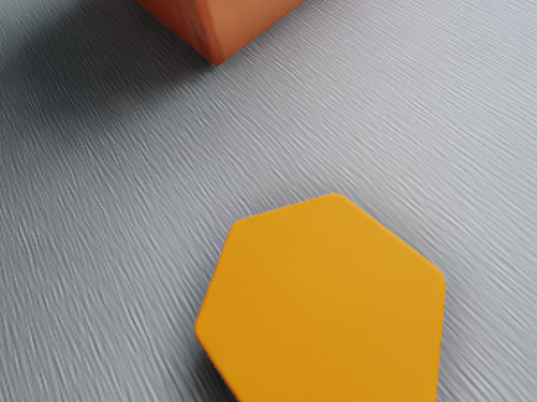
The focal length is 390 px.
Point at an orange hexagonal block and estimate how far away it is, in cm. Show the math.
Location: (352, 372)
Edge pixels: (201, 346), (443, 305)
Apparent span = √((443 - 201)² + (346 - 305)²) = 245 px
Real span ≈ 4.8 cm
Depth = focal length · real span / apparent span = 390 · 4.8 / 245 = 7.6 cm
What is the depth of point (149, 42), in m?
0.159
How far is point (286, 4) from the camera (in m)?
0.147
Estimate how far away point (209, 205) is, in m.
0.112
